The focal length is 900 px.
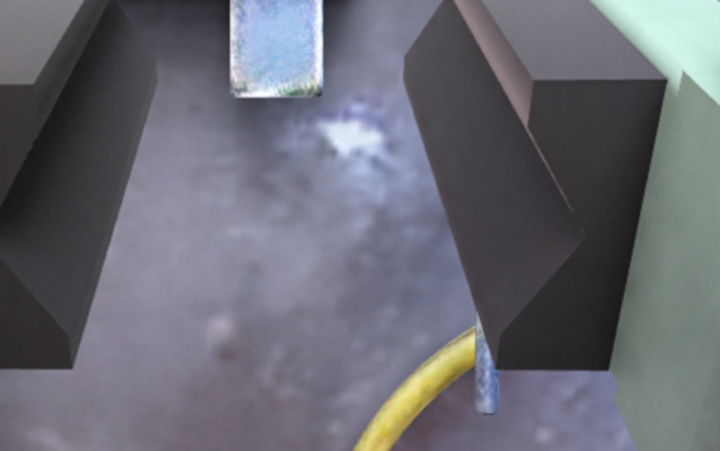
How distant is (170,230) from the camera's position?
173mm

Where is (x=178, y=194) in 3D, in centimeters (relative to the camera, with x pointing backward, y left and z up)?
(-17.2, 3.5, 0.6)

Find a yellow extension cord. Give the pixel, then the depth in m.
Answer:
(430,375), 0.178 m

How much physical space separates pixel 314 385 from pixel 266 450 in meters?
0.017

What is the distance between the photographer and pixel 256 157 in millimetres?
172

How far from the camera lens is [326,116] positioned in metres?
0.171

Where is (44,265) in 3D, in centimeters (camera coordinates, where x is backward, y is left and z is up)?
(-6.0, 2.2, -0.3)

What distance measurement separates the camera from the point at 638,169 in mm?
56

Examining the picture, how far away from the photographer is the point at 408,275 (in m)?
0.179

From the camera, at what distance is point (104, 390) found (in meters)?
0.179

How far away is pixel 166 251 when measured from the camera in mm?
174

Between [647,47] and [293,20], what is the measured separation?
3.78 inches

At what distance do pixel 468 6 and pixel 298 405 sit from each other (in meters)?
0.128

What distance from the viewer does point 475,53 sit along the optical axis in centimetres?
8.6
